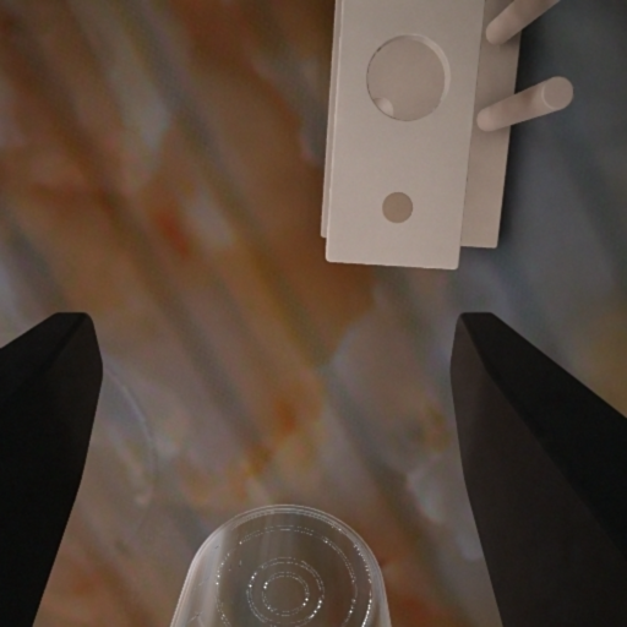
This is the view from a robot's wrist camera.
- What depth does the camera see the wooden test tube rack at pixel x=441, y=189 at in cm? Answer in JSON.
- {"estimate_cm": 16.7}
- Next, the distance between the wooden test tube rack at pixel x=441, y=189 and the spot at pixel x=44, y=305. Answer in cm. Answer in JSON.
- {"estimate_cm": 16.6}
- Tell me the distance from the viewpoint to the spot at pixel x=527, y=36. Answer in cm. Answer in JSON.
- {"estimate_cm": 24.0}
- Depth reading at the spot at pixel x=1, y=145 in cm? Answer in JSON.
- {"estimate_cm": 24.8}
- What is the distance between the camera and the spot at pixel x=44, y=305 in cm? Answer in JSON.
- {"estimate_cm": 25.9}
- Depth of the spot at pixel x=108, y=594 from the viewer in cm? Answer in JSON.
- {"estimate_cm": 28.2}
